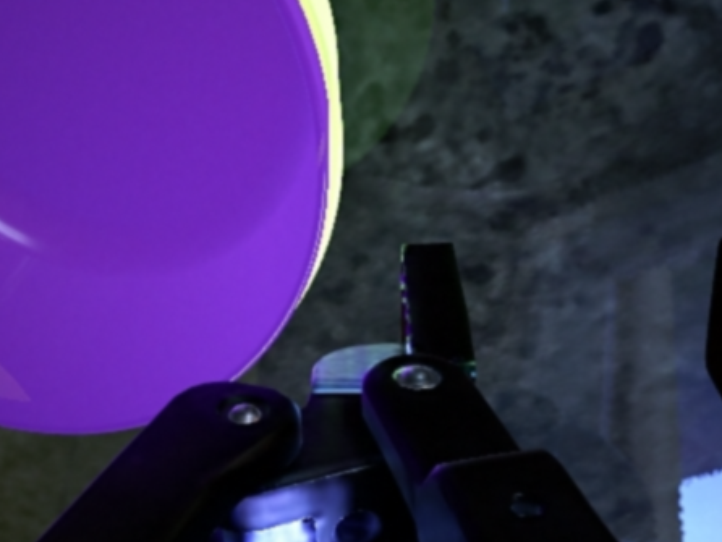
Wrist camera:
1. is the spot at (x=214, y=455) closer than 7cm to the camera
No
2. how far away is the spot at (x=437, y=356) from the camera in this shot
Approx. 12.8cm
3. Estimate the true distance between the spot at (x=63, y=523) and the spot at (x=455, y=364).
Approx. 4.5cm
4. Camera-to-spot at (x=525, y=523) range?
Approx. 9.4cm
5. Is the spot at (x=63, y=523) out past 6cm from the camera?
Yes
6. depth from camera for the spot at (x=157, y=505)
Approx. 10.4cm
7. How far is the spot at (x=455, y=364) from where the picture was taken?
Approx. 12.7cm
